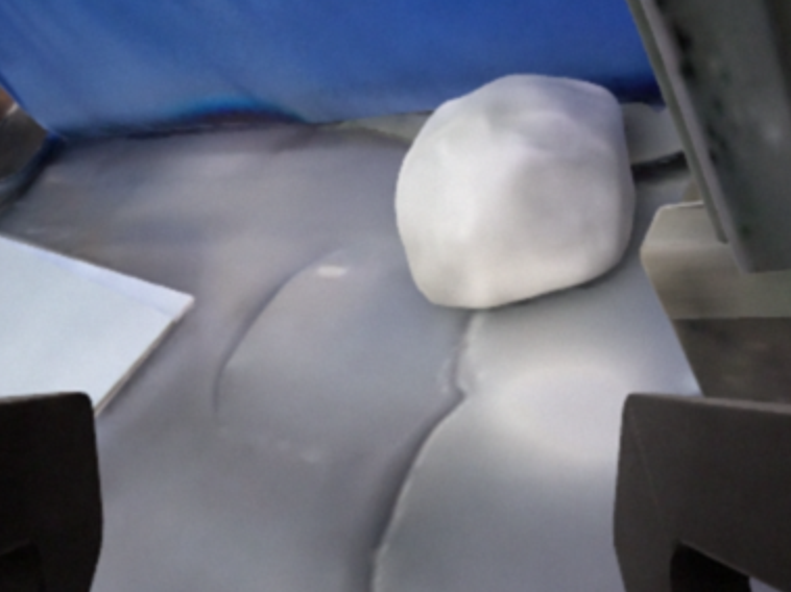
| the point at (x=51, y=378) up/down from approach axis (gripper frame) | 11.9 cm down |
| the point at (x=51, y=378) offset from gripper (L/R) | 13.7 cm left |
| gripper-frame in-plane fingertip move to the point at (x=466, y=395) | 3.2 cm right; 8.2 cm down |
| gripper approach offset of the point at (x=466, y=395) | 20.1 cm |
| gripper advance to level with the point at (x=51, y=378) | 30.5 cm |
